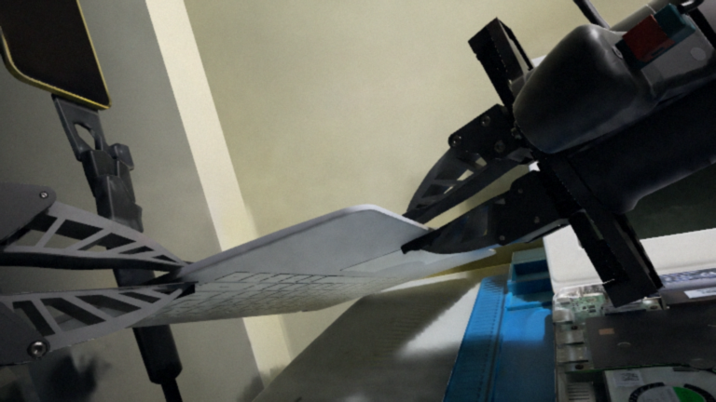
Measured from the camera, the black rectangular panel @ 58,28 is 378 millimetres away.
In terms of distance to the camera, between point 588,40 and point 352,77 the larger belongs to point 352,77.
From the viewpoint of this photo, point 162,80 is 521 millimetres away.
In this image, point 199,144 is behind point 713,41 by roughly 370 millimetres.
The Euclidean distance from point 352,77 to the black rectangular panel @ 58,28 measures 263 millimetres.
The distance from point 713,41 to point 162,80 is 489 millimetres.
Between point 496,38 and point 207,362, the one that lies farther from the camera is point 207,362.
